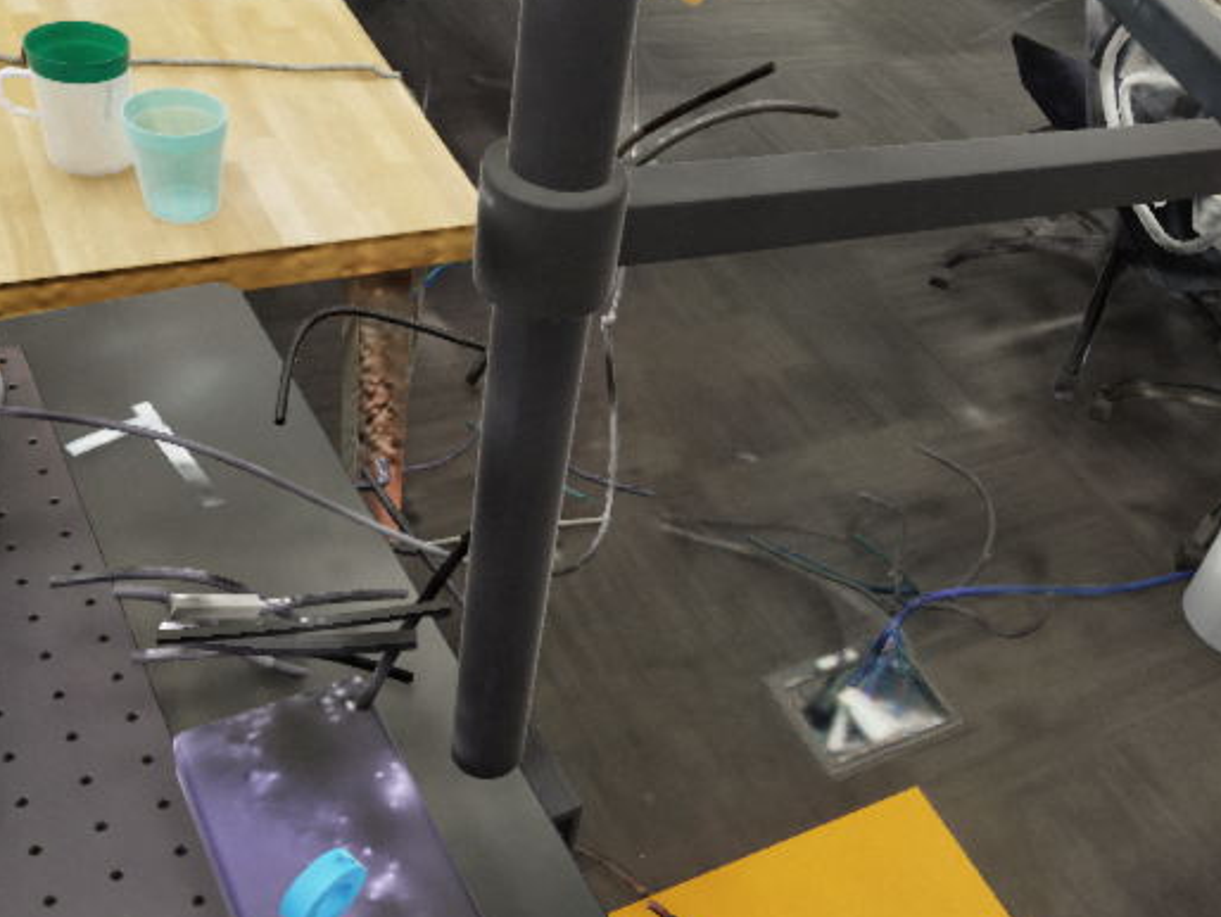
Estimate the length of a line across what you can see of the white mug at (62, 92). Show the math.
True span ≈ 11.6 cm
Opposite edges: (62, 21), (62, 171)
Span in the image = 171 − 21 = 150 px
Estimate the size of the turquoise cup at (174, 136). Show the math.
True span ≈ 10.5 cm
Opposite edges: (174, 87), (174, 223)
Span in the image = 223 − 87 = 136 px
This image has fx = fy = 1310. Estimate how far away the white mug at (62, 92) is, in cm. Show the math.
Distance from the camera = focal length × true span ÷ span in the image = 1310 × 11.6 ÷ 150 = 101.3 cm
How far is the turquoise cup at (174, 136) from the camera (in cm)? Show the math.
Distance from the camera = focal length × true span ÷ span in the image = 1310 × 10.5 ÷ 136 = 101.1 cm
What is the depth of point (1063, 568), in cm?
199.1
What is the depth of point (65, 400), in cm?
75.8
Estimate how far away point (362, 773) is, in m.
0.564
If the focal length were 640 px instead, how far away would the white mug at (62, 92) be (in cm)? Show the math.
Distance from the camera = focal length × true span ÷ span in the image = 640 × 11.6 ÷ 150 = 49.5 cm
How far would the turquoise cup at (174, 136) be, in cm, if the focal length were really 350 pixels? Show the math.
Distance from the camera = focal length × true span ÷ span in the image = 350 × 10.5 ÷ 136 = 27.0 cm
